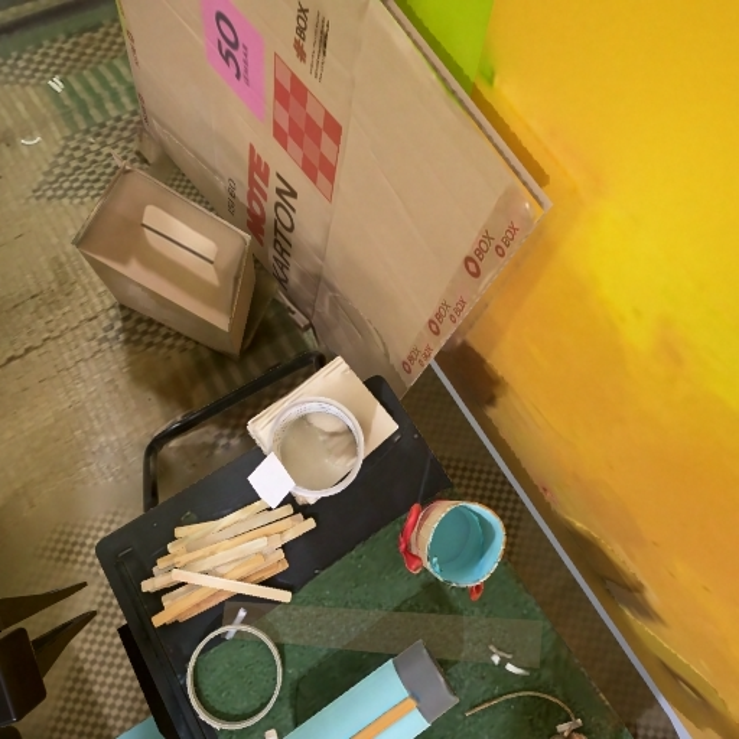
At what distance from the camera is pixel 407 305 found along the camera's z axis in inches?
21.31

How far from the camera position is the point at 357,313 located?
67.9 cm

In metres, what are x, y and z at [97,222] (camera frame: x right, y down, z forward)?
(-0.386, -0.208, 0.738)

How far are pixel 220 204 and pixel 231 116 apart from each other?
0.832 feet

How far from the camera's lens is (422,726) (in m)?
0.477

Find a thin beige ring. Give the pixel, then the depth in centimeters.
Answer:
(266, 638), 53.6 centimeters

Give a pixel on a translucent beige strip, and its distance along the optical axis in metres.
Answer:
[449, 638], 0.545 metres

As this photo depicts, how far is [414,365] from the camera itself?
1.959ft

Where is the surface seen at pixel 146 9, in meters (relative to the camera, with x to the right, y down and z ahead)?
(-0.284, -0.459, 0.663)

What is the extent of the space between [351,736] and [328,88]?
0.581 m

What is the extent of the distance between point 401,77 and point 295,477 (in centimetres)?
39.1

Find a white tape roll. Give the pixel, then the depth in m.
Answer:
(273,492), 0.490 m

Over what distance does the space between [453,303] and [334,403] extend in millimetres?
155

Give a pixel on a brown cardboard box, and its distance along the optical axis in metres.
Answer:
(171, 263), 0.724 metres

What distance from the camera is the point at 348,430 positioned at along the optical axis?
0.574 meters

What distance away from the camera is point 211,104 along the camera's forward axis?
678mm

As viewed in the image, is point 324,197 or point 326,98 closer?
point 326,98

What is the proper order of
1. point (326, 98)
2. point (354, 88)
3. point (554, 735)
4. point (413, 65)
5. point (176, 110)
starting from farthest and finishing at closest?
1. point (176, 110)
2. point (554, 735)
3. point (326, 98)
4. point (354, 88)
5. point (413, 65)

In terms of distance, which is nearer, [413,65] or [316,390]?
[413,65]

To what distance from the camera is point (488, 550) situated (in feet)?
1.568

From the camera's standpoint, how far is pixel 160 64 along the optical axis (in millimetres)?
731
